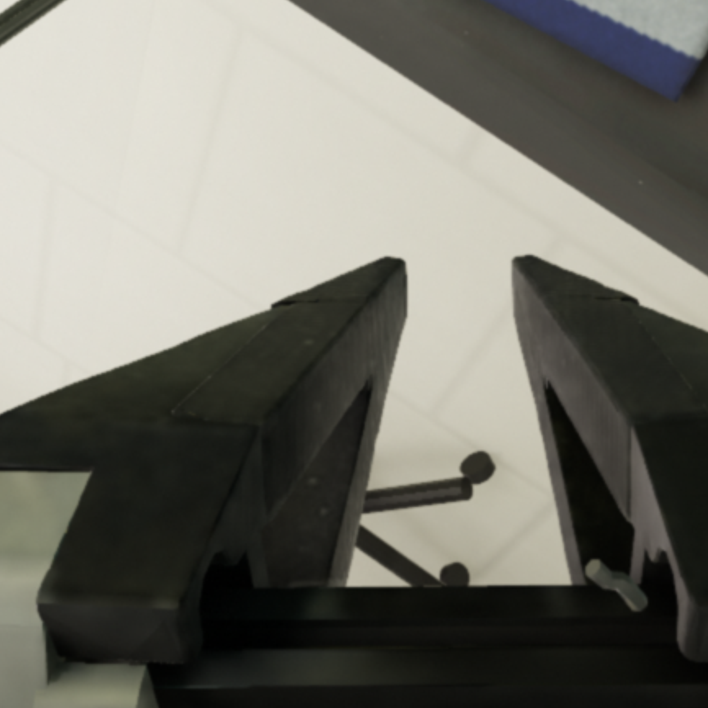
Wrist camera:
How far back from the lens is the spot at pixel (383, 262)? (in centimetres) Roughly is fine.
The spot at pixel (383, 262) sits about 16 cm away.
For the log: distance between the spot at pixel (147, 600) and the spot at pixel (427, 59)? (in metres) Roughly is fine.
0.36 m or so.
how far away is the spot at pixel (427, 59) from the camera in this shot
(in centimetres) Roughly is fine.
41 cm from the camera.
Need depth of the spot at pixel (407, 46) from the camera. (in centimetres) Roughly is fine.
The camera is 41 cm from the spot at pixel (407, 46).
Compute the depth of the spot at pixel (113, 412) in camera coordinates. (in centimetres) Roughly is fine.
Roughly 10 cm.
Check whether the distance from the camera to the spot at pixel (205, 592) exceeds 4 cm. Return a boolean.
true
